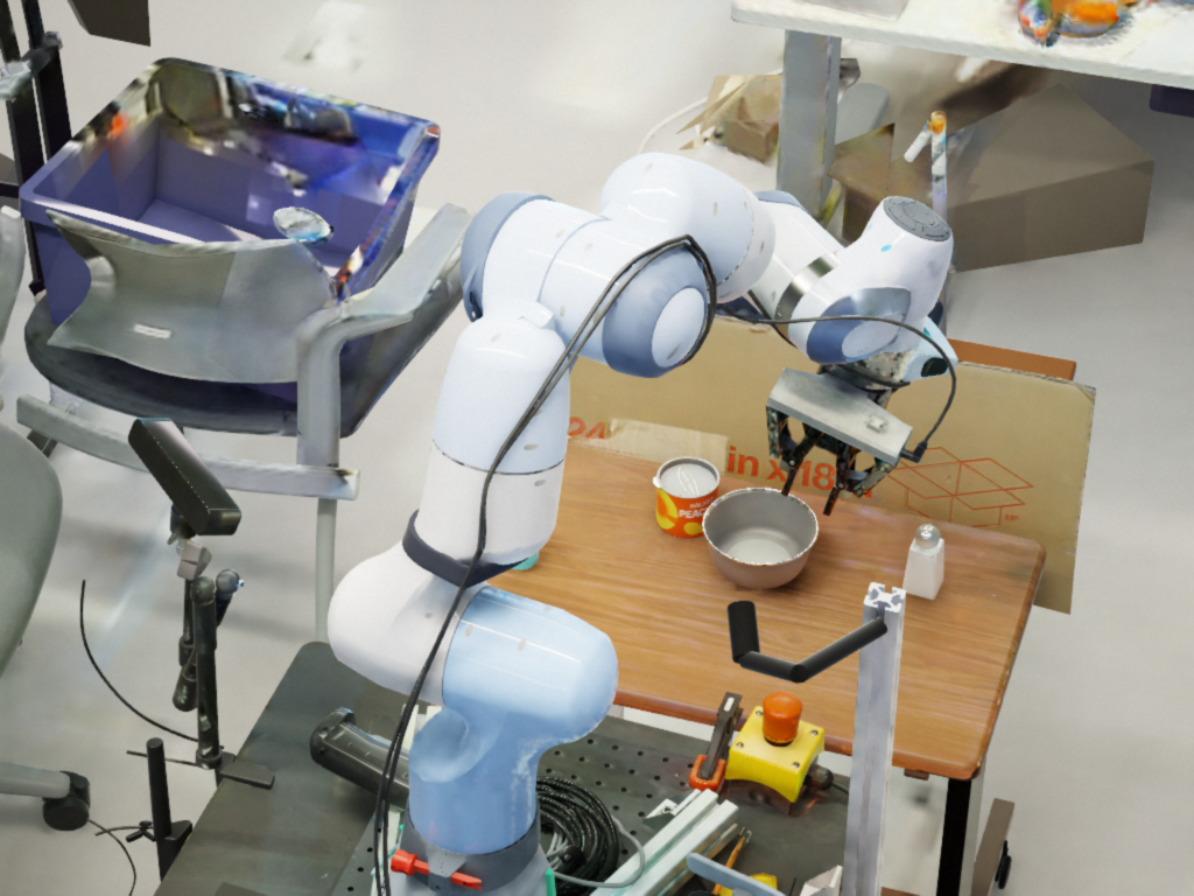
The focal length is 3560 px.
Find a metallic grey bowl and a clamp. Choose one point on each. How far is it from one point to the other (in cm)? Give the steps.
Metallic grey bowl: at (767, 555), depth ≈ 365.9 cm
Clamp: at (711, 769), depth ≈ 341.0 cm
Difference in the image plane ≈ 20.7 cm
Depth difference = 365.9 - 341.0 = 24.9 cm
Distance = √(difference in the image plane² + depth difference²) = √(20.7² + 24.9²) = 32.4 cm
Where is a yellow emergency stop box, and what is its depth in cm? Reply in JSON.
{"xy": [778, 751], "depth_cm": 337.7}
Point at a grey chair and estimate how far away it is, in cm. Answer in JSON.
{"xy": [154, 341], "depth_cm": 407.5}
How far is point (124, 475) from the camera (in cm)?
491.0
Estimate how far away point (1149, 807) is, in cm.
445.1
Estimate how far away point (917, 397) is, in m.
3.683
